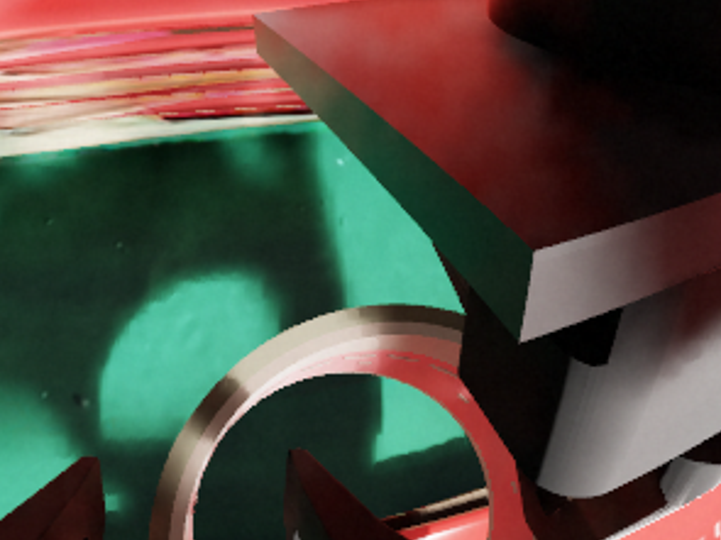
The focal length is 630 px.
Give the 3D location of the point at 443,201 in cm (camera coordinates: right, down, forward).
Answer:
(0.5, -0.4, 3.9)

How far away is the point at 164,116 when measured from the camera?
20.8 cm

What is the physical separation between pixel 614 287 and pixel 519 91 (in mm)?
21

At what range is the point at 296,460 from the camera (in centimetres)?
9.6

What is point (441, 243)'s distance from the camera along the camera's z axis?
0.041 meters

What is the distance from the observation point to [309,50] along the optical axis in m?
0.062

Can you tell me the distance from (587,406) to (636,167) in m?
0.017

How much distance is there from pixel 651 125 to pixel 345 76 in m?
0.026

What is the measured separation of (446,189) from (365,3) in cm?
5.4

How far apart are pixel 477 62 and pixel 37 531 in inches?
2.84

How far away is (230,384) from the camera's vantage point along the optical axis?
0.109 metres

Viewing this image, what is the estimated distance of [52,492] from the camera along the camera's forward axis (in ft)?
0.259

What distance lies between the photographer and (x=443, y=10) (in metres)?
0.076

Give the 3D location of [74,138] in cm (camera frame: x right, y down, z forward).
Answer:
(-9.7, -4.5, 19.7)

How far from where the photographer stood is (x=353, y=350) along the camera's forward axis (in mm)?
130

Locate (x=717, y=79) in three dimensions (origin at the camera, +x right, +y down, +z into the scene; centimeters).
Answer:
(3.2, -1.5, 4.8)

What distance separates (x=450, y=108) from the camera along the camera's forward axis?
4.7cm

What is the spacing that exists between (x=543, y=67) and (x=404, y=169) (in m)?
0.021
